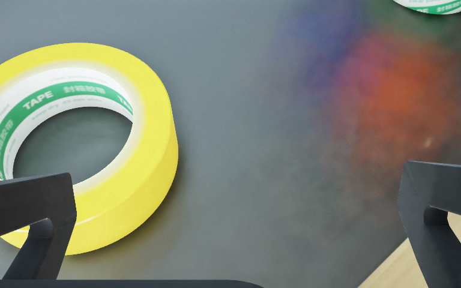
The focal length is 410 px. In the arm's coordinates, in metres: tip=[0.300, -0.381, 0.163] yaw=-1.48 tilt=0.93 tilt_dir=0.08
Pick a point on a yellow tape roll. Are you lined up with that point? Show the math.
Yellow tape roll: at (99, 76)
Going straight down, the gripper lands at: (230, 285)
Error right in the image ≈ -0.076 m
Error up in the image ≈ 0.108 m
Image right, in the arm's axes = (cos(yaw), sin(yaw)) = (cos(-1.48), sin(-1.48)) = (0.091, -0.996)
Image up, in the arm's axes = (-sin(yaw), cos(yaw)) = (0.996, 0.091)
Move = error right * image right + error up * image up = -0.076 * (0.091, -0.996) + 0.108 * (0.996, 0.091) = (0.101, 0.086) m
Target = tip + move = (0.300, -0.381) + (0.101, 0.086) = (0.401, -0.295) m
Length of the move = sqrt(0.101^2 + 0.086^2) = 0.133 m
Lined up (within 0.02 m)? 0.133 >= 0.02, so no
